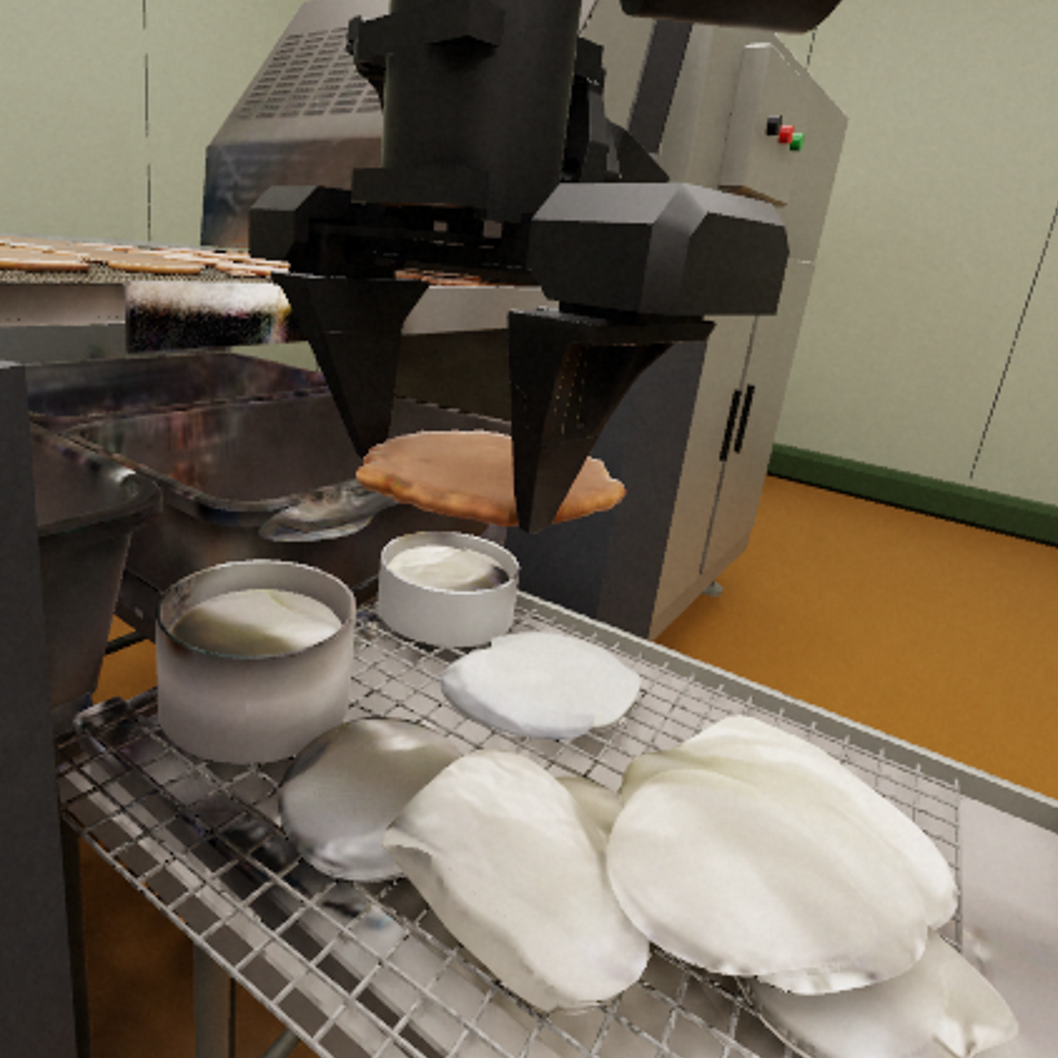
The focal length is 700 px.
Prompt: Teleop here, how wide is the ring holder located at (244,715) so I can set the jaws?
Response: 12.7 centimeters

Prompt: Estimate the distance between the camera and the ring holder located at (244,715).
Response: 45.0 centimeters

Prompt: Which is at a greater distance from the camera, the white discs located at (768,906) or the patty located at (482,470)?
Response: The white discs

